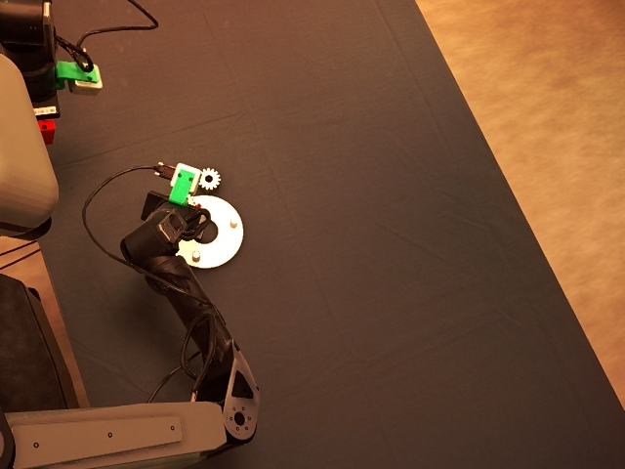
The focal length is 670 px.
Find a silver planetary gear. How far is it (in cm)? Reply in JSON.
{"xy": [214, 186], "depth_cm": 123.1}
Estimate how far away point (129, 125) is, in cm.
126.8
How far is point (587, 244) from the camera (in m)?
2.376
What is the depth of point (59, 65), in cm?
94.7
